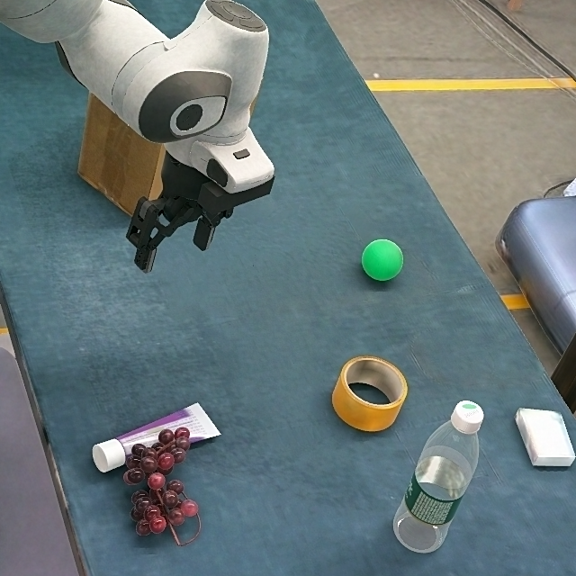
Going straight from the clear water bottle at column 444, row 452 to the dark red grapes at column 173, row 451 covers 32 cm.
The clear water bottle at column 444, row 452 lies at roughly 148 cm from the camera.
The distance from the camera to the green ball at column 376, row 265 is 188 cm.
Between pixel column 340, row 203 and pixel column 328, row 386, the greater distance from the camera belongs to pixel column 340, row 203.
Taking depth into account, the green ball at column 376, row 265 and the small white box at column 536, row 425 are 32 cm apart.
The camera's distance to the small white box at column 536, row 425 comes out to 176 cm.
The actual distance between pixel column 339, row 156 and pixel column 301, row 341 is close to 42 cm.
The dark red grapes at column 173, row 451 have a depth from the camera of 156 cm.
